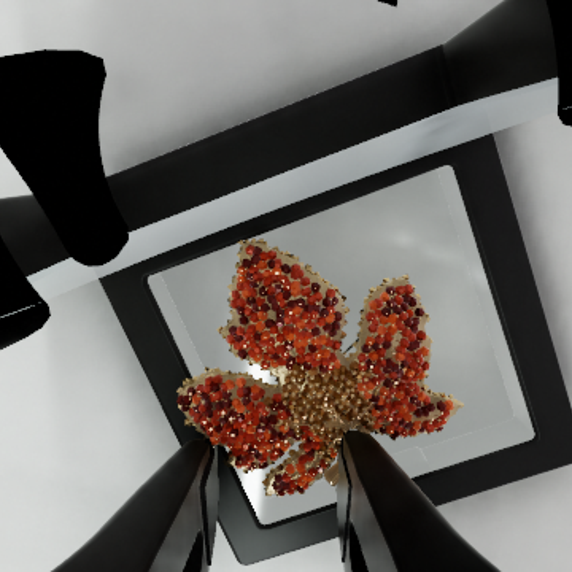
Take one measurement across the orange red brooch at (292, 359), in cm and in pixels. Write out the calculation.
Actual size ≈ 4.4 cm
Edge pixels: (185, 414), (419, 294)
Apparent size = sqrt((419 - 185)^2 + (414 - 294)^2) = 263 px
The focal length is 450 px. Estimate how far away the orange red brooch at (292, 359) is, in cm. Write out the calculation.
Distance from the camera = focal length * actual size / apparent size = 450 * 4.4 / 263 = 7.5 cm
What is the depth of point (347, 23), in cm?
7.7
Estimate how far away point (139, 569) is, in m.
0.04
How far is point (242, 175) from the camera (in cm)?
6.6
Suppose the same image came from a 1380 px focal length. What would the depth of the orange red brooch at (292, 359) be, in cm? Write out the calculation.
Distance from the camera = focal length * actual size / apparent size = 1380 * 4.4 / 263 = 23.1 cm
